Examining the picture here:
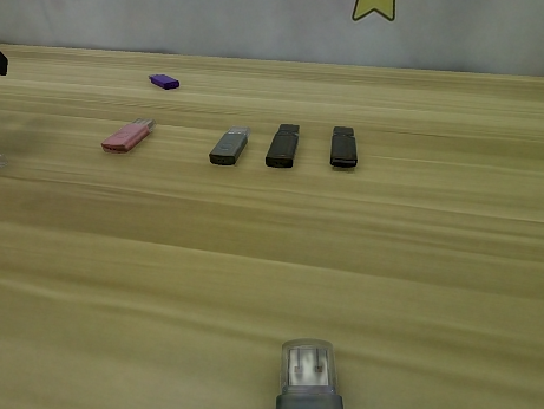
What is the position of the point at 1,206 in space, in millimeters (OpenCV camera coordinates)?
(-153, 2, 185)

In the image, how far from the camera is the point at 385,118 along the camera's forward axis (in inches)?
10.97

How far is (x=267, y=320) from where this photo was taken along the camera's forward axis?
116 millimetres

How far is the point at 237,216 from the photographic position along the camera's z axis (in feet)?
0.554

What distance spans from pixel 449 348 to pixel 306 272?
62mm

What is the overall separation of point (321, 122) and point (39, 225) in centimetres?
21.7

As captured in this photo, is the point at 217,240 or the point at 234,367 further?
the point at 217,240

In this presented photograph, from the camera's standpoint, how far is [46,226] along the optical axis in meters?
0.169

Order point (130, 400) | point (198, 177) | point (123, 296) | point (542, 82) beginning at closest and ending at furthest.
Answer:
1. point (130, 400)
2. point (123, 296)
3. point (198, 177)
4. point (542, 82)

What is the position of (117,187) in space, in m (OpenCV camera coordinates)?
(-0.096, -0.010, 0.197)

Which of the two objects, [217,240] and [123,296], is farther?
[217,240]

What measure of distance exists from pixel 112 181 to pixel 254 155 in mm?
95

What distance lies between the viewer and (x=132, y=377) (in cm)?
10.2

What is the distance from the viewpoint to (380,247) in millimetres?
145

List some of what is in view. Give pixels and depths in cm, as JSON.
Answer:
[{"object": "pink usb drive", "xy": [113, 144], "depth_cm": 22.9}, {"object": "black usb drive", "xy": [279, 145], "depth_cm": 22.0}, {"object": "grey usb drive", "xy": [225, 153], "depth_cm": 21.3}]

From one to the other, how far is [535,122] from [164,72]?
0.429 metres

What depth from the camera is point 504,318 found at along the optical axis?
11.0cm

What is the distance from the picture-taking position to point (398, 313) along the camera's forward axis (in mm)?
115
